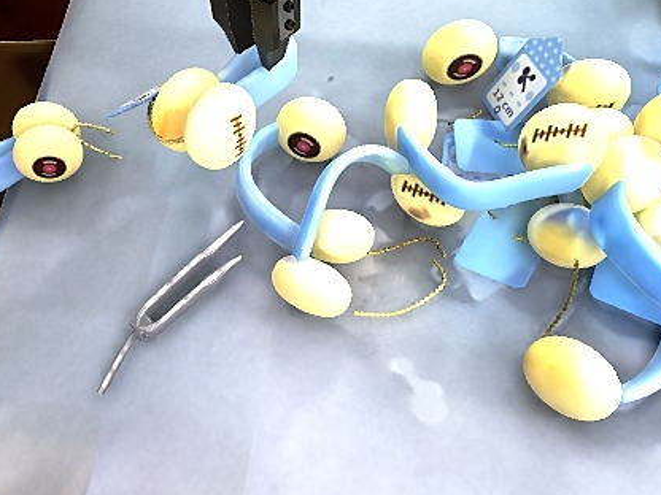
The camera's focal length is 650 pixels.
Query: Distance of the yellow blue accessory @ [202, 121] from the lens?
A. 294 millimeters
B. 2879 millimeters
C. 629 millimeters
D. 1345 millimeters
Result: A
Query: What is the distance between the camera and the surface at [485, 238]?
A. 560 millimeters
B. 386 millimeters
Result: B
Query: Is the surface at [660, 286] at less than 800 millimeters from the camera?
A. Yes
B. No
Result: A
